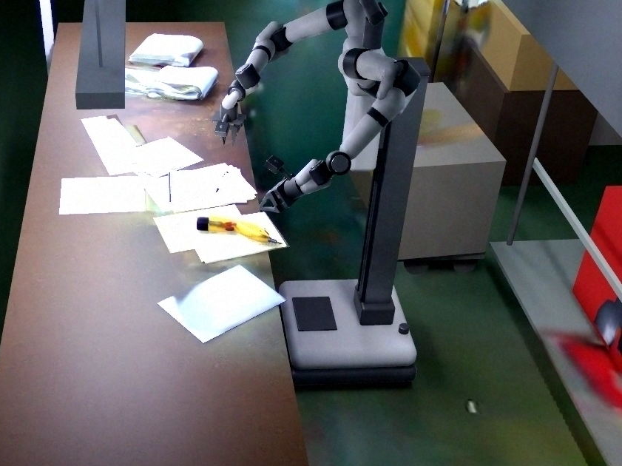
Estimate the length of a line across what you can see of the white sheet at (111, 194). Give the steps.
Physical span: about 26.9 cm
Edges: (60, 196), (144, 193)
Span in the image = sqrt((144 - 60)^2 + (196 - 193)^2) = 84 px
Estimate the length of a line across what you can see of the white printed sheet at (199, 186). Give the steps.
Physical span: about 24.7 cm
Edges: (168, 188), (243, 185)
Span in the image = sqrt((243 - 168)^2 + (188 - 185)^2) = 75 px
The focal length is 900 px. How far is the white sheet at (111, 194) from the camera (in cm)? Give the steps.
Distance from the camera = focal length * physical span / span in the image = 900 * 26.9 / 84 = 288.2 cm
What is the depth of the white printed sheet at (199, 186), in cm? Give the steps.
Distance from the camera = focal length * physical span / span in the image = 900 * 24.7 / 75 = 296.4 cm
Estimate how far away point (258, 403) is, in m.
2.217
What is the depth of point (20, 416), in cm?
215.7
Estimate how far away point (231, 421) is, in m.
2.165
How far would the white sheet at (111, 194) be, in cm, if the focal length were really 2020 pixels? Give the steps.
Distance from the camera = focal length * physical span / span in the image = 2020 * 26.9 / 84 = 646.9 cm
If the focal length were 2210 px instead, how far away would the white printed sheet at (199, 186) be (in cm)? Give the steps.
Distance from the camera = focal length * physical span / span in the image = 2210 * 24.7 / 75 = 727.8 cm
